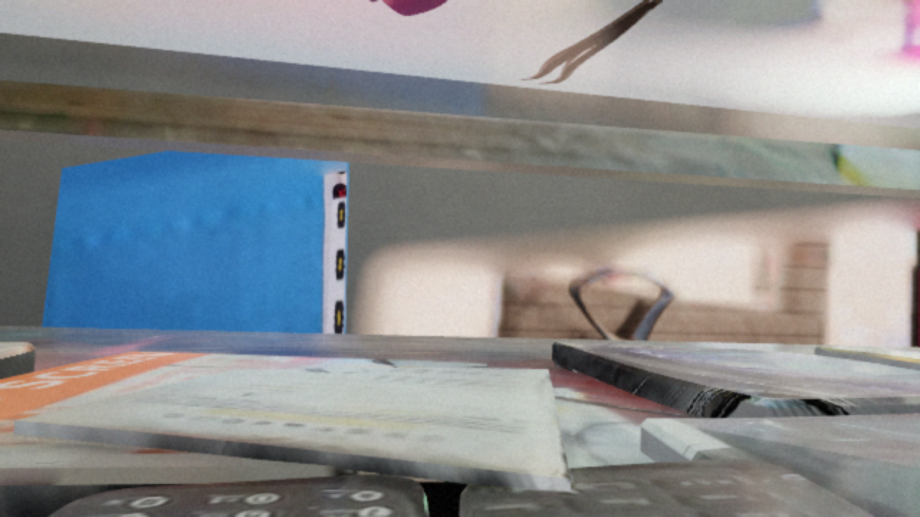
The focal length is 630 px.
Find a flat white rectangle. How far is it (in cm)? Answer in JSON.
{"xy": [371, 410], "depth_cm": 13.3}
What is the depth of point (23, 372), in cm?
19.4
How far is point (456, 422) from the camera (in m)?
0.124
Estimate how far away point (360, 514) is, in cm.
8.2
